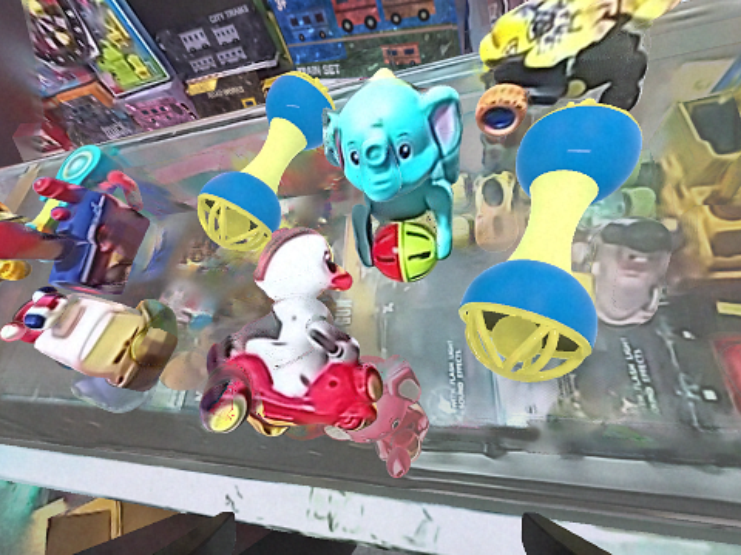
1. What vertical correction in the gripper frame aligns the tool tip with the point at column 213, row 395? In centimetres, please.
1.3 up
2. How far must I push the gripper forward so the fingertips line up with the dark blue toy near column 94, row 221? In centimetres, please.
18.2
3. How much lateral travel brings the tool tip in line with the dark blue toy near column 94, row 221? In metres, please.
0.245 left
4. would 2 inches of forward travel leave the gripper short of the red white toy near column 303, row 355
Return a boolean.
True
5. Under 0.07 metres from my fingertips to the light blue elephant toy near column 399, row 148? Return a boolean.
False
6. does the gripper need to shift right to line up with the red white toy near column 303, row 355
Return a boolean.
False
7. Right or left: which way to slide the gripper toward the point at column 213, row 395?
left
